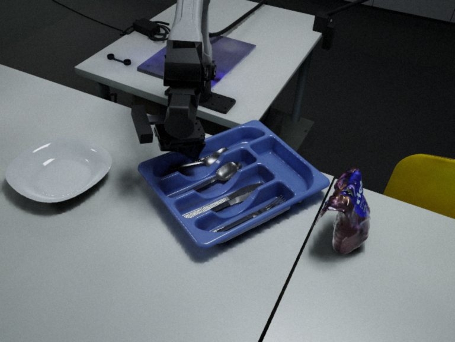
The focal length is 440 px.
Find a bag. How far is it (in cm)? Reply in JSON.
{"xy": [351, 187], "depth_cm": 82.3}
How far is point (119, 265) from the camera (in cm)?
84.5
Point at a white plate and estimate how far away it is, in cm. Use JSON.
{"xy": [69, 155], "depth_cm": 106.3}
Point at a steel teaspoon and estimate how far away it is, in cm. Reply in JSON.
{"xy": [212, 158], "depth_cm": 107.6}
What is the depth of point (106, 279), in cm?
82.0
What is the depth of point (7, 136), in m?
1.12
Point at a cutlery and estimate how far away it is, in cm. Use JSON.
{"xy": [228, 168], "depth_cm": 103.8}
